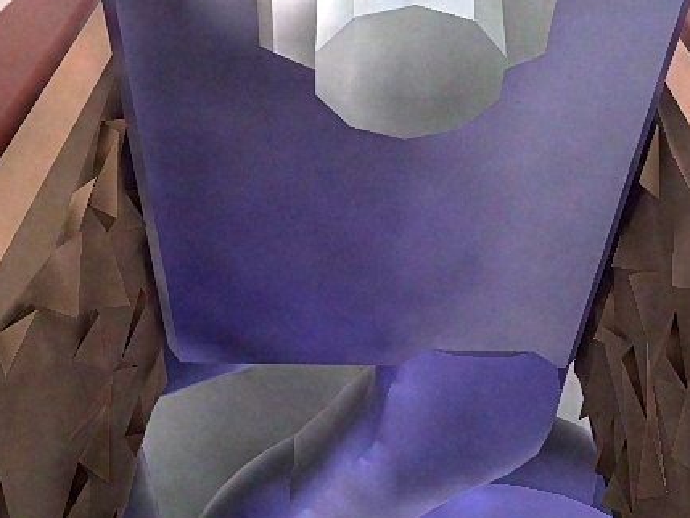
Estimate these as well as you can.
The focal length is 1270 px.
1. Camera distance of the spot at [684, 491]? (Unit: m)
~0.049 metres
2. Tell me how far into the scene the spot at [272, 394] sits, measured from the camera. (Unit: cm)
~14.9 centimetres
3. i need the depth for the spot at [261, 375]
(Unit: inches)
~5.7 inches
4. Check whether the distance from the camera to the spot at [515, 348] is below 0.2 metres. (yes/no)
yes
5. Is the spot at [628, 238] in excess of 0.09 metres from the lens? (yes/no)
no
